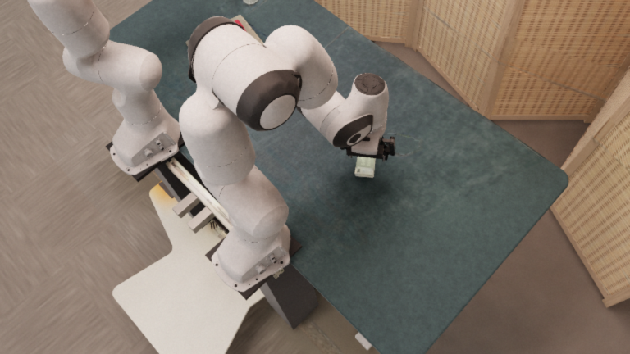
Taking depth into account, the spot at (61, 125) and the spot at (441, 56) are 1.9 m apart.
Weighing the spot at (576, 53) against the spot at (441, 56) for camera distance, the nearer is the spot at (576, 53).
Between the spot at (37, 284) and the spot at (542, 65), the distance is 2.3 m.
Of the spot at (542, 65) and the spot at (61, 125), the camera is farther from the spot at (61, 125).
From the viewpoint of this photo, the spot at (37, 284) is 2.2 m away.
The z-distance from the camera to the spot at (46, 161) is 2.4 m.
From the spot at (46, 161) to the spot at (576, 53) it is 2.4 m.
